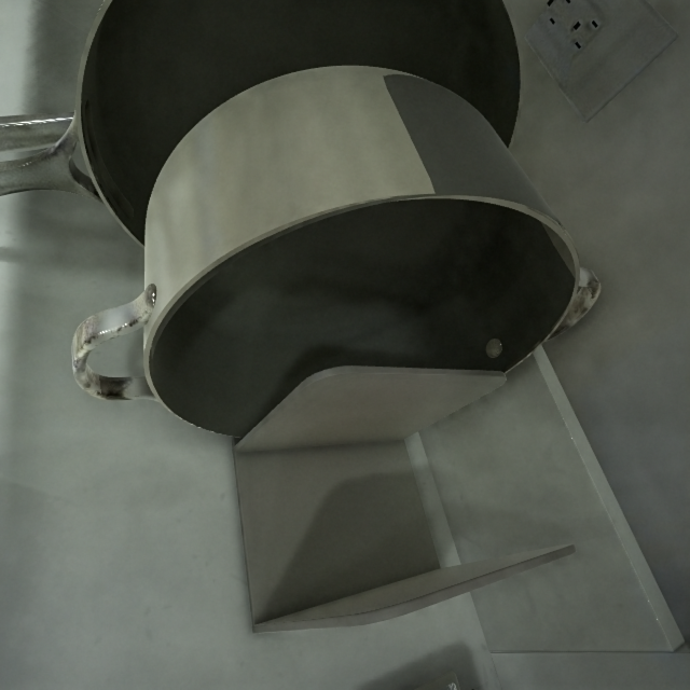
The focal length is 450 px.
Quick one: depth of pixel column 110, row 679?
Pixel column 110, row 679 sits about 255 mm away.
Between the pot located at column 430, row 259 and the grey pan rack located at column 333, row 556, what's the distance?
Straight line: 264 mm.
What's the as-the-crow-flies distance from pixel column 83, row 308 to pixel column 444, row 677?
Just about 404 mm.
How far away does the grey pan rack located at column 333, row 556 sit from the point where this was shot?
352 mm, roughly.
